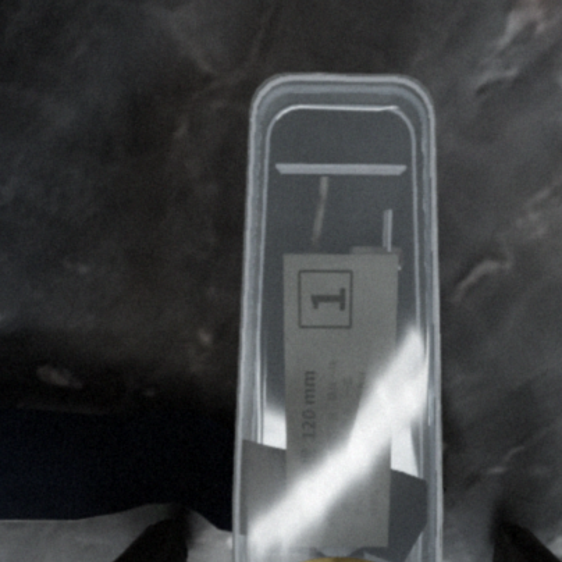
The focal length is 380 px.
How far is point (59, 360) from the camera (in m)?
0.084
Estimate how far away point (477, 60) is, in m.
0.075
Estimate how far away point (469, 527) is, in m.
0.093
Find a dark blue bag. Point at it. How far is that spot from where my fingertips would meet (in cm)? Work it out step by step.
Where the fingertips would meet: pixel (340, 548), depth: about 8.7 cm
Dark blue bag: pixel (14, 445), depth: about 7.1 cm
Forward = object depth - fingertip depth = 7.1 - 8.7 = -1.6 cm
Right of the fingertips: about -6.1 cm
Down from the fingertips: about -3.0 cm
Distance = sqrt(forward^2 + right^2 + down^2) = sqrt((-1.6)^2 + (-6.1)^2 + (-3.0)^2) = 7.0 cm
